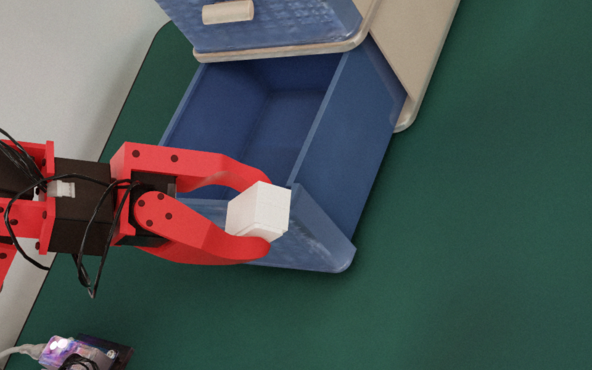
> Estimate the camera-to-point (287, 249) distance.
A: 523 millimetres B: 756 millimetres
A
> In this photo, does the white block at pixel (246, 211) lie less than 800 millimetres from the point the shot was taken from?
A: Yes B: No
A
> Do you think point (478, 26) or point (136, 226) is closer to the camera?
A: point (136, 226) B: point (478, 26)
A
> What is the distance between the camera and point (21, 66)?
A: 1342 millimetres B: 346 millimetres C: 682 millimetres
C
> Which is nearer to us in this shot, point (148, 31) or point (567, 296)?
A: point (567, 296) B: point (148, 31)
A
